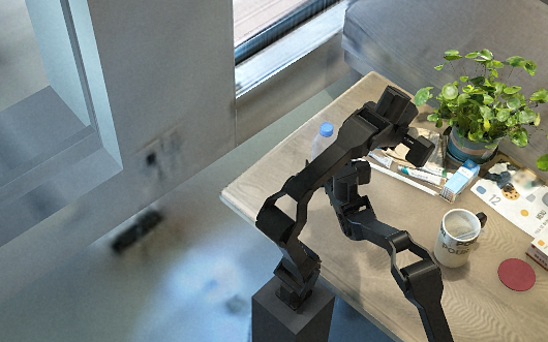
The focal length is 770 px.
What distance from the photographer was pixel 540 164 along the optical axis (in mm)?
1977

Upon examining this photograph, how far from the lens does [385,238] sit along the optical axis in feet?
5.234

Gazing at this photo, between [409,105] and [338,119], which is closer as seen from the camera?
[409,105]

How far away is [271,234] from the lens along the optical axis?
1.479m

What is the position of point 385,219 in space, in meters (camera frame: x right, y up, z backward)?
(0.283, -0.123, -1.959)

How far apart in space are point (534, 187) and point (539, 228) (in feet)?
0.426

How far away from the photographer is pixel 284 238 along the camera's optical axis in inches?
58.08

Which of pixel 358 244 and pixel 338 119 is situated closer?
pixel 358 244

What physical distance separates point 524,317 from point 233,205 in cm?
75.6

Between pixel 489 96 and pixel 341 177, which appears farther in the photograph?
pixel 489 96

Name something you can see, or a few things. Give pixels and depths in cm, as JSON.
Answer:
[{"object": "white printed leaflet", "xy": [497, 186], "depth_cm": 202.8}, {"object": "red round coaster", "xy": [514, 280], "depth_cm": 185.3}, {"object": "green potted plant", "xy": [467, 118], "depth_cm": 199.2}]

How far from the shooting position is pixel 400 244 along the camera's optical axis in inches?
61.79

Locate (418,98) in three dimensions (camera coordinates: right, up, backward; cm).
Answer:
(37.2, 18.6, -197.0)

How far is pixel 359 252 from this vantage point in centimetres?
189.7

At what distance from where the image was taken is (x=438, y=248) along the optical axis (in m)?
1.852

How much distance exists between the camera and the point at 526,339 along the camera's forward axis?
176.5 centimetres

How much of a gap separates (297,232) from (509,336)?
625 mm

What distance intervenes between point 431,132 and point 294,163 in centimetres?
38.4
